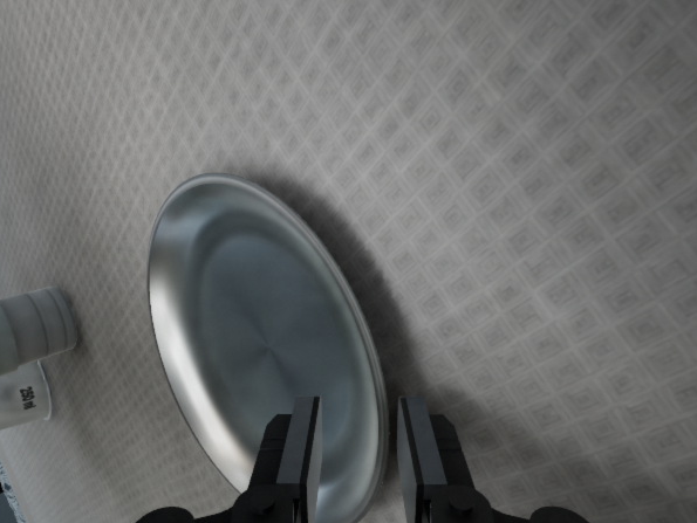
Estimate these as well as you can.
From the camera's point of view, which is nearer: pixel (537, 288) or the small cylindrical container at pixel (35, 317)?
Pixel (537, 288), I think.
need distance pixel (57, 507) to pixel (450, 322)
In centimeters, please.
~56.3 cm
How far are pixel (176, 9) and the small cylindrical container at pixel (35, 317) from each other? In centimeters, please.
About 24.1 cm apart.
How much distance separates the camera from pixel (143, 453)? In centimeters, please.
33.7 cm, roughly.
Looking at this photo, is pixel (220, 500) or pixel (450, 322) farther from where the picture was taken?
I'd go with pixel (220, 500).
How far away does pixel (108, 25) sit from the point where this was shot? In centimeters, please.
It's about 23.7 cm away.
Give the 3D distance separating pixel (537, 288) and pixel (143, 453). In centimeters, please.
About 29.9 cm apart.
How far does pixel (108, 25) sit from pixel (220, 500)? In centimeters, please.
It's about 24.0 cm.
